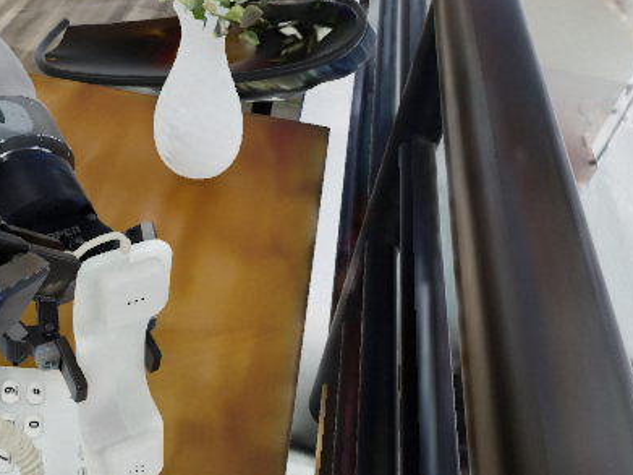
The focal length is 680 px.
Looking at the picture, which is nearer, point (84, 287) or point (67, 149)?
point (84, 287)

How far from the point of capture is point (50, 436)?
519 mm

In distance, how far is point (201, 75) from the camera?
70.1 cm

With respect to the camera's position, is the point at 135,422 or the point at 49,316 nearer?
the point at 49,316

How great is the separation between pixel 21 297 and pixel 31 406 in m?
0.33

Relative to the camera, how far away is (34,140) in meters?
0.48

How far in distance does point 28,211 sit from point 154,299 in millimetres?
137

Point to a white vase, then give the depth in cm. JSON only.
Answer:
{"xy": [201, 128], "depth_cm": 72.8}

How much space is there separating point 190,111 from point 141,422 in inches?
14.59

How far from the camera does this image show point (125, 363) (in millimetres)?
429

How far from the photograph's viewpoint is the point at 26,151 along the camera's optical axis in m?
0.47

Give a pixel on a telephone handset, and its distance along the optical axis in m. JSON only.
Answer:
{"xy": [107, 321], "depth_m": 0.360}

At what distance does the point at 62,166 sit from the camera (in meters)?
0.48

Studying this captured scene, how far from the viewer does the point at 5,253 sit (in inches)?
10.71

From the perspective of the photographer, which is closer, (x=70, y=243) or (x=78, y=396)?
(x=78, y=396)

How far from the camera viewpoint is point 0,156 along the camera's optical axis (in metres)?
0.47

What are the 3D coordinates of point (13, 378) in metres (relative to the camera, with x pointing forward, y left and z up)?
(0.537, 0.244, -0.113)

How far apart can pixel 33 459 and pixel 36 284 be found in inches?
6.46

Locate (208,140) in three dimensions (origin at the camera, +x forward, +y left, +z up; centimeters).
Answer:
(73.7, 12.1, 10.7)
